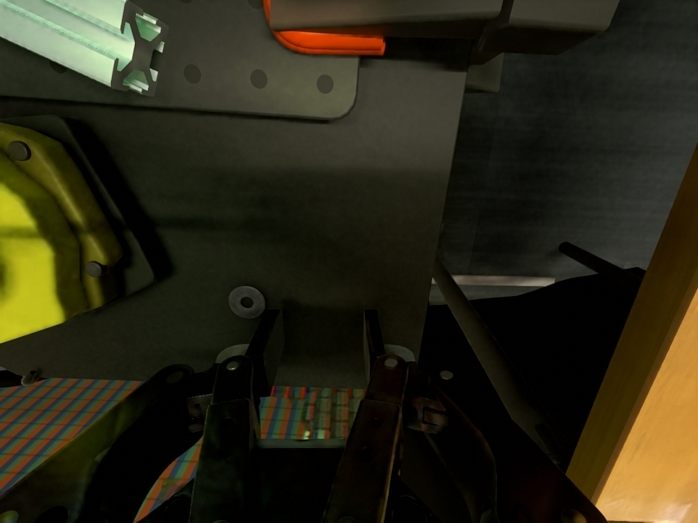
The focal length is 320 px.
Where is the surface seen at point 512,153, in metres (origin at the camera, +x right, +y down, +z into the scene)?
(0.477, -0.314, 0.941)

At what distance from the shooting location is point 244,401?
0.09 m

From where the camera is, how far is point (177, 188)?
0.496 ft

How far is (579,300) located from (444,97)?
98.9cm

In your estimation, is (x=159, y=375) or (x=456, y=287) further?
(x=456, y=287)

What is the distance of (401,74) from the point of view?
133 millimetres

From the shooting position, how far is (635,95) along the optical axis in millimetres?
882

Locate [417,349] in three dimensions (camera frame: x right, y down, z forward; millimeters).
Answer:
(39, 50, 182)

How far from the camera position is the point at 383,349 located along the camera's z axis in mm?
127

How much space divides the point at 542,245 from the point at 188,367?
3.782 feet

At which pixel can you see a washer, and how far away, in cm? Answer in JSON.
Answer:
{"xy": [245, 290], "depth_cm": 16.7}

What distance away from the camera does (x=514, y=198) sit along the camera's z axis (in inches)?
38.87

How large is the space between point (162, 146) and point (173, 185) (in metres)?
0.02

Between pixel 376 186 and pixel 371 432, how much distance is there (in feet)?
0.34

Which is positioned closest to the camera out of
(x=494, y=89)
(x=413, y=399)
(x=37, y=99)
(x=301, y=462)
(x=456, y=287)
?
(x=301, y=462)

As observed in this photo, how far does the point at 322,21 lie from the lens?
0.338ft

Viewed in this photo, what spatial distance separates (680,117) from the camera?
90.1cm

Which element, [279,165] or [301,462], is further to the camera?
[279,165]
